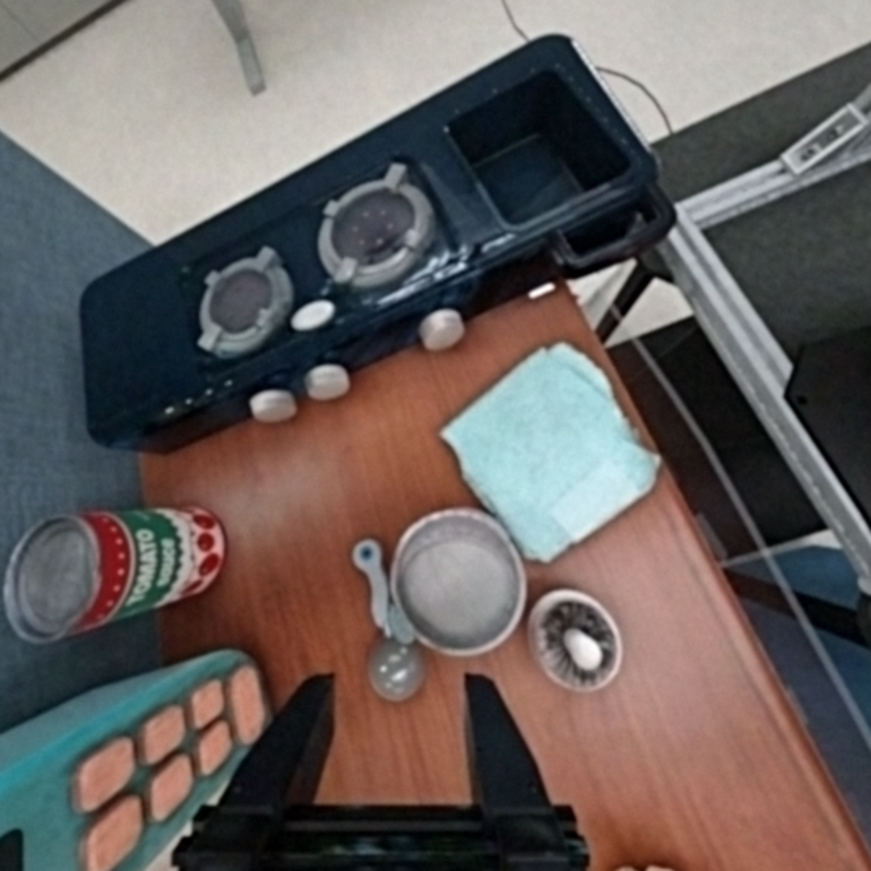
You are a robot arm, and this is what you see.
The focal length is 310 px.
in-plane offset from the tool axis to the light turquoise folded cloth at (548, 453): right by 3.4 inches, up by 3.7 inches
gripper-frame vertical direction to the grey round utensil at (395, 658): down
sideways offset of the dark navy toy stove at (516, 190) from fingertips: right by 3.1 inches
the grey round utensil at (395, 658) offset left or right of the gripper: left by 0.3 inches
